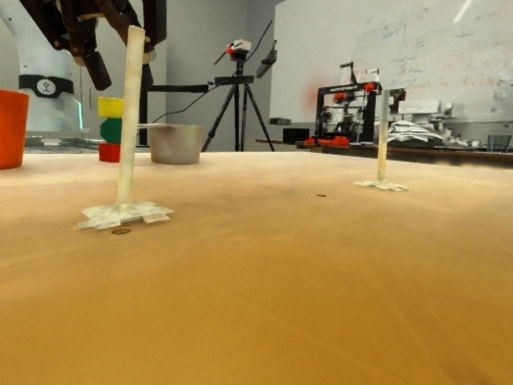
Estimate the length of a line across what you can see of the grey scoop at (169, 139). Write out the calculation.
True size ≈ 5.9 cm
Edges: (168, 164), (170, 124)
Apparent size = √((170 − 168)² + (164 − 124)²) = 40 px
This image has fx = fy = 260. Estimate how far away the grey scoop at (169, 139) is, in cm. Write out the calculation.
Distance = focal length × true size ÷ apparent size = 260 × 5.9 ÷ 40 = 38.4 cm
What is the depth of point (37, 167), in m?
0.308
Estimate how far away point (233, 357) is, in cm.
5.7
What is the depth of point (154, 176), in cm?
27.7
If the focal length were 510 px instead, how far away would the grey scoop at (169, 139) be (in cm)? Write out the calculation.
Distance = focal length × true size ÷ apparent size = 510 × 5.9 ÷ 40 = 75.2 cm
